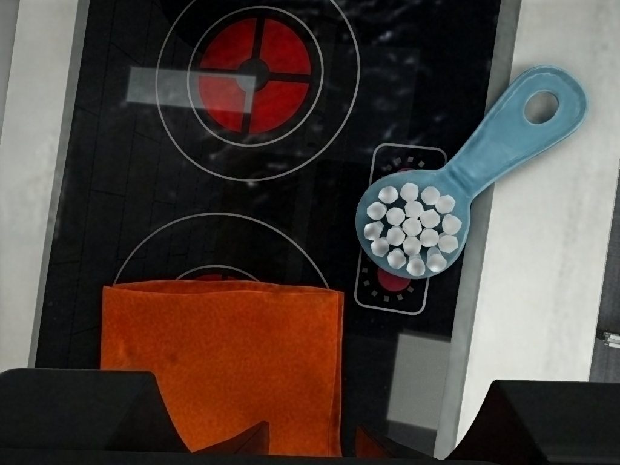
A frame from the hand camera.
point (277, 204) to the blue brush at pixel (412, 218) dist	6.0 cm.
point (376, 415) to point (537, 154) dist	11.9 cm.
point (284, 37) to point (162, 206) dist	9.1 cm.
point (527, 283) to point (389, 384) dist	6.7 cm.
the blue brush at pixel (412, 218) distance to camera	13.2 cm.
